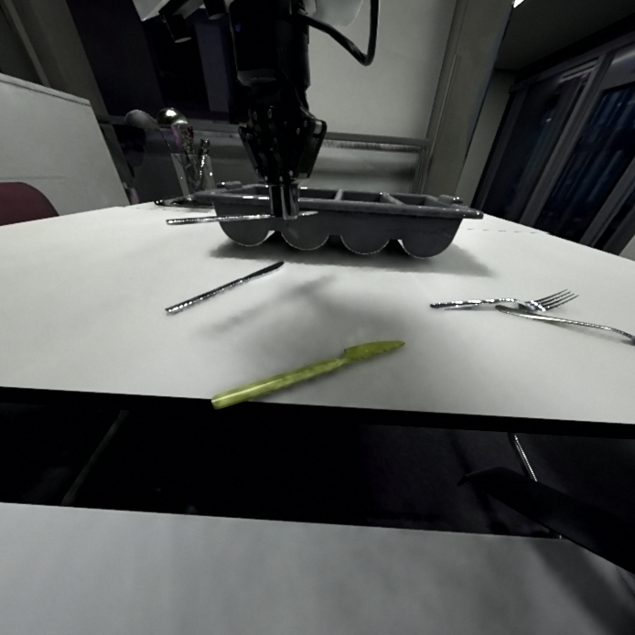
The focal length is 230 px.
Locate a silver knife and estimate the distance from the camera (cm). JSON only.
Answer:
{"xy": [180, 221], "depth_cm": 23.2}

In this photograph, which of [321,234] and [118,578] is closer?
[118,578]

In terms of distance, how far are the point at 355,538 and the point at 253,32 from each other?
1.217 feet

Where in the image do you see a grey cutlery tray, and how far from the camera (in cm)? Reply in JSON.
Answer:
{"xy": [382, 217], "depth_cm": 42.8}

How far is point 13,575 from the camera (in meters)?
0.09

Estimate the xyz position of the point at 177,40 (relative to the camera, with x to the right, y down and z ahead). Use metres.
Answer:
(-0.120, -0.241, 0.217)

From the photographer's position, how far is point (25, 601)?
0.274 feet

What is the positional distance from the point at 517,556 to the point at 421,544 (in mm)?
40

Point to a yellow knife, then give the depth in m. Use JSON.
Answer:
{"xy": [357, 350], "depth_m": 0.217}

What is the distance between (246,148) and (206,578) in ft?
1.27

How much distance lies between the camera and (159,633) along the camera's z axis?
75 mm

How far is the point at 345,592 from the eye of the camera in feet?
0.26

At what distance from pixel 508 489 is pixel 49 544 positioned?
20.9cm

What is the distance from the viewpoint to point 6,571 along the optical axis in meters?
0.09

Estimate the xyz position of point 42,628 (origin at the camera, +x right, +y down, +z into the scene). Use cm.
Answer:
(-9.2, 10.5, 7.8)

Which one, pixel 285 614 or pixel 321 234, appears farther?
pixel 321 234

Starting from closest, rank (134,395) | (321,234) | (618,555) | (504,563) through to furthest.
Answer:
(618,555) → (504,563) → (134,395) → (321,234)

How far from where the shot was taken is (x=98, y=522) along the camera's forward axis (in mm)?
102

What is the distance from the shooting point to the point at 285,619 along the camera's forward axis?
76 mm

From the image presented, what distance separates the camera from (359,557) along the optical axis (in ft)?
0.29
